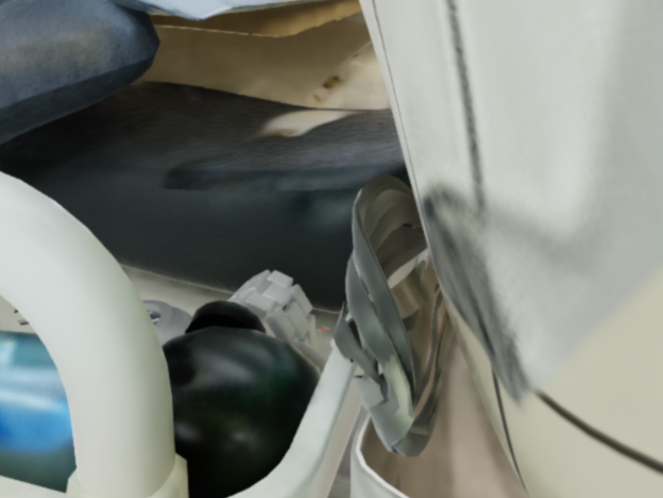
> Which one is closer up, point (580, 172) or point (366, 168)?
point (580, 172)
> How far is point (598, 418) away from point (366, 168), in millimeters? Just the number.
135
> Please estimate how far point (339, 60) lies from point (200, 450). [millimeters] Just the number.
230
